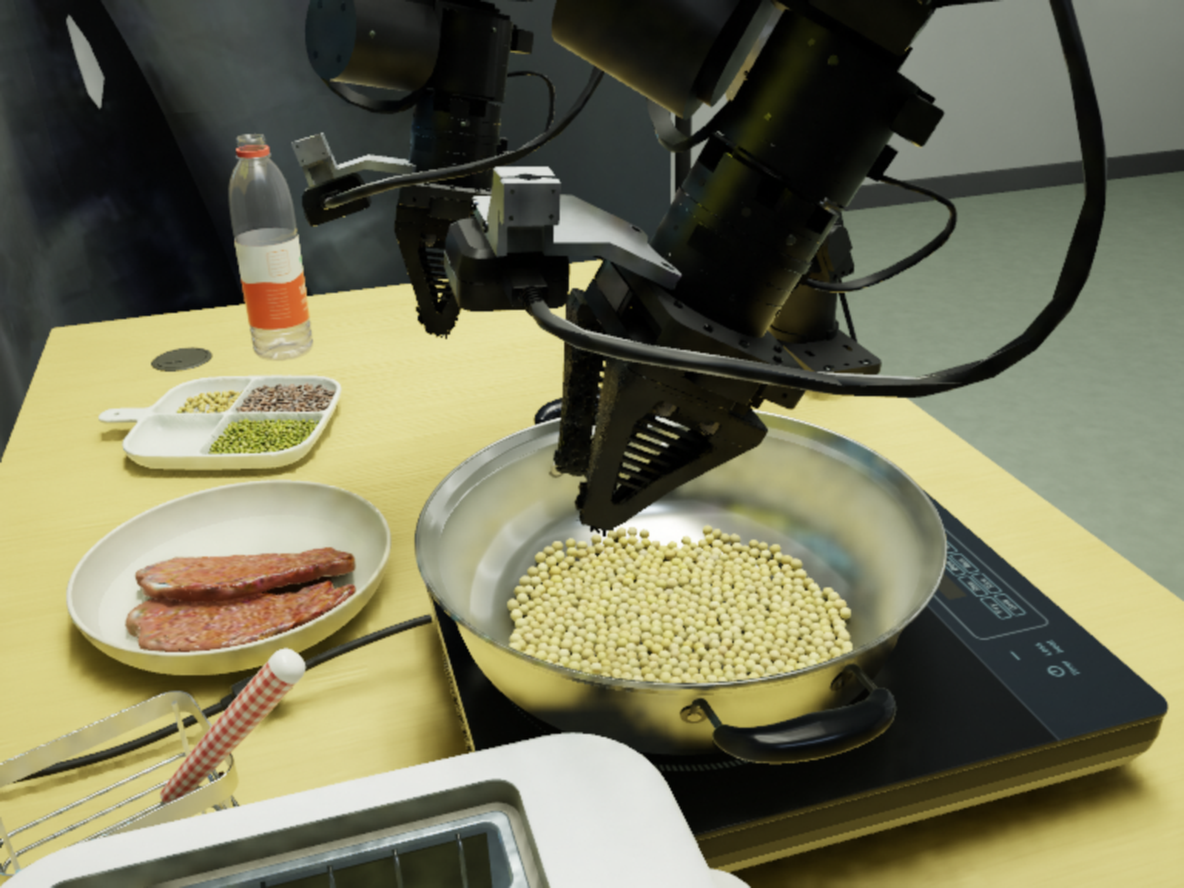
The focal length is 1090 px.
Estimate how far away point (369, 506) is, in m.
0.793
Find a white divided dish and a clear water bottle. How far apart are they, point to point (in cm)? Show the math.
White divided dish: at (273, 409), depth ≈ 98.7 cm
Clear water bottle: at (273, 329), depth ≈ 109.9 cm
Gap in the image plane ≈ 9.1 cm
Depth gap = 109.9 − 98.7 = 11.2 cm
Straight-line distance = √(gap in the image plane² + depth gap²) = √(9.1² + 11.2²) = 14.4 cm
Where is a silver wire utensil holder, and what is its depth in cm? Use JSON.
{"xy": [79, 742], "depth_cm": 48.7}
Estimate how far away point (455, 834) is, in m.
0.365
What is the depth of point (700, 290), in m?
0.398
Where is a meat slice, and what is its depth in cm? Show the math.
Position in the image: (225, 583)
Edges: (137, 583), (354, 569)
Size in the image = √((354 − 137)² + (583 − 569)²) = 217 px
Physical size ≈ 14.2 cm
Distance from the camera = focal length × physical size ÷ size in the image = 1090 × 14.2 ÷ 217 = 71.3 cm
